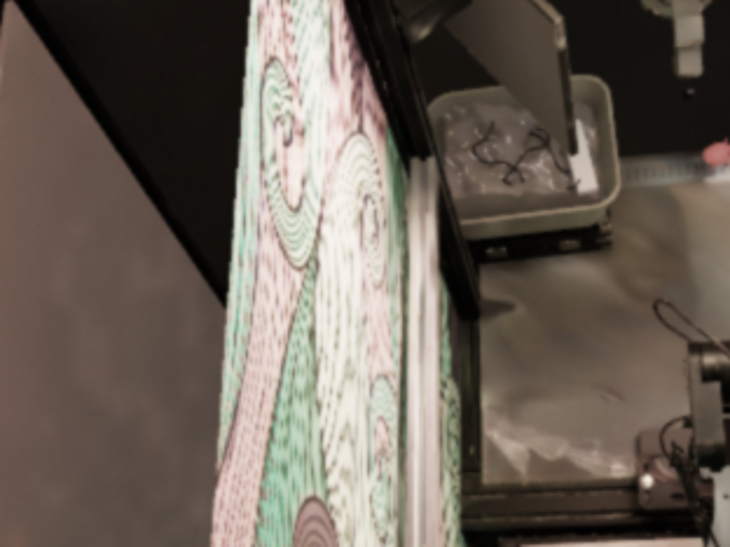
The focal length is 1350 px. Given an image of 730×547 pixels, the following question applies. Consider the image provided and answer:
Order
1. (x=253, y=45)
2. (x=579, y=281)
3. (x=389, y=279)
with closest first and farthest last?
(x=253, y=45) → (x=389, y=279) → (x=579, y=281)

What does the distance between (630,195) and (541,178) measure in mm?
186

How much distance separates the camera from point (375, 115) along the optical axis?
51.54 inches

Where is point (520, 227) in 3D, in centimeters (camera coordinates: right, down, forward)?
(19.7, -5.7, 171.9)

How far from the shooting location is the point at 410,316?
1.345 meters

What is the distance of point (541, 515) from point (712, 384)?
47.5 cm

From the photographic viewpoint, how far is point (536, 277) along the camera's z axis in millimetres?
1786

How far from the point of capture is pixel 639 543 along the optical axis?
5.249 ft

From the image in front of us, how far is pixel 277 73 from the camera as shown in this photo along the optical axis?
942 millimetres

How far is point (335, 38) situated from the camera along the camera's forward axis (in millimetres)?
1156

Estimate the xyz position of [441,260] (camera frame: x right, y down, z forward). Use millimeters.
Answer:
(92, -15, 1635)

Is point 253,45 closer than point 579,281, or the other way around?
point 253,45

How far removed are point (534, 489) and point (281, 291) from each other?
83.2 centimetres

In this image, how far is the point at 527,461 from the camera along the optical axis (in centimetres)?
167.2

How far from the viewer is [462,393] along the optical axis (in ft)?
5.681

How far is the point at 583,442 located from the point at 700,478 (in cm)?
23.7

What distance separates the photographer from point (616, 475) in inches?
64.61

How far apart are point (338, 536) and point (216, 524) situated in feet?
0.966

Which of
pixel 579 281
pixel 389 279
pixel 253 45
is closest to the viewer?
pixel 253 45

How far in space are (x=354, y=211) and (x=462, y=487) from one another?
61.2 centimetres

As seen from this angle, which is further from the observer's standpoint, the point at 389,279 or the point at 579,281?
the point at 579,281

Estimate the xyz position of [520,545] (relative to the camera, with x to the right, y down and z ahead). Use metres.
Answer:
(0.191, 0.334, 1.642)
